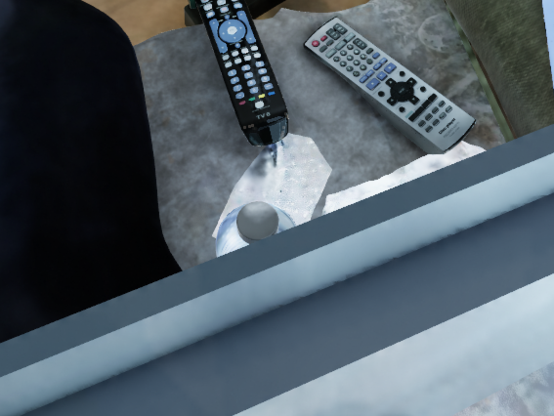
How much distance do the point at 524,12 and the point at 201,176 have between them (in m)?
0.343

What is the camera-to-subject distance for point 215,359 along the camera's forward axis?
32.8cm

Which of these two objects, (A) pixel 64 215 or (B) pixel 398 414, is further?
(A) pixel 64 215

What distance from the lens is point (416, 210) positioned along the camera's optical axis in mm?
303

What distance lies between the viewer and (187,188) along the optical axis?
78.5cm

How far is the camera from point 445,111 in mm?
784

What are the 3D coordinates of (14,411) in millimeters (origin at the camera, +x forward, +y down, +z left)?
(317, 76, 98)

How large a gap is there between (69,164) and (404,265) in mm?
361

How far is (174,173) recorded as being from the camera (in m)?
0.791

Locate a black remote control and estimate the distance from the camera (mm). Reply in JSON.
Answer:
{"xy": [268, 123], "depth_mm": 759}

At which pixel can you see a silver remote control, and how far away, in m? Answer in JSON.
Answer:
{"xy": [424, 106], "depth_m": 0.786}

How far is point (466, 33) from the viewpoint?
0.825 m

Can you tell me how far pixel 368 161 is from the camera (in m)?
0.796

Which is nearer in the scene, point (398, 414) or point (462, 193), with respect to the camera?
point (462, 193)

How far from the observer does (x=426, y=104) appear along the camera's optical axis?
787 millimetres

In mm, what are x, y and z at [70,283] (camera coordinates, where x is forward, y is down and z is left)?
(599, 54, 147)

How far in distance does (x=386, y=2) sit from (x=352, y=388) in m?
0.583

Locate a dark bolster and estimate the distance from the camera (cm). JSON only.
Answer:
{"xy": [27, 89], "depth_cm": 63.6}

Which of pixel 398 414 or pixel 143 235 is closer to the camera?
pixel 398 414

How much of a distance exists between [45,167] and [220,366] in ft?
1.125
